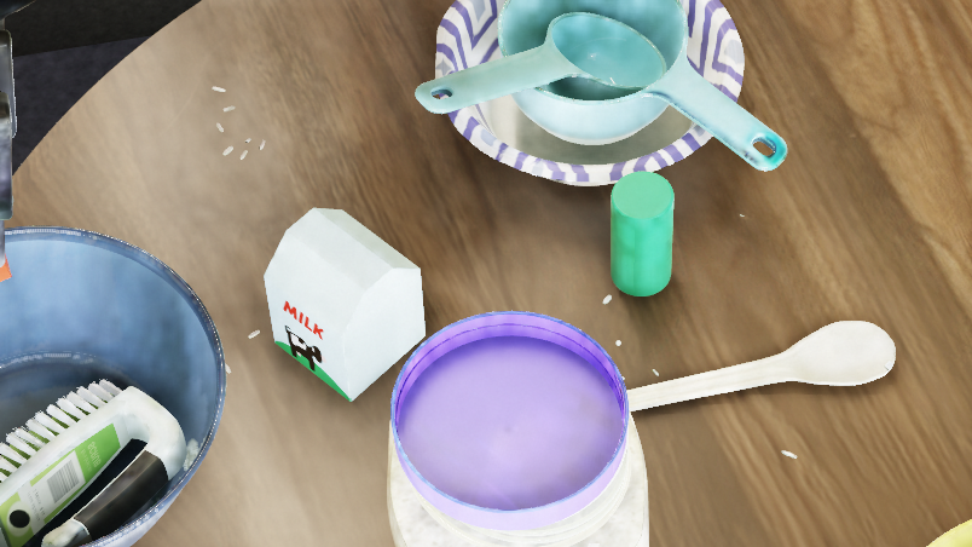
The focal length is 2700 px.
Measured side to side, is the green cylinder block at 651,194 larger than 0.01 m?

Yes

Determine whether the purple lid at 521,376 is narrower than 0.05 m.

No

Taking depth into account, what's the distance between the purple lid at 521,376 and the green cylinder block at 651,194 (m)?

0.2

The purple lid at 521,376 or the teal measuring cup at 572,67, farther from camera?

teal measuring cup

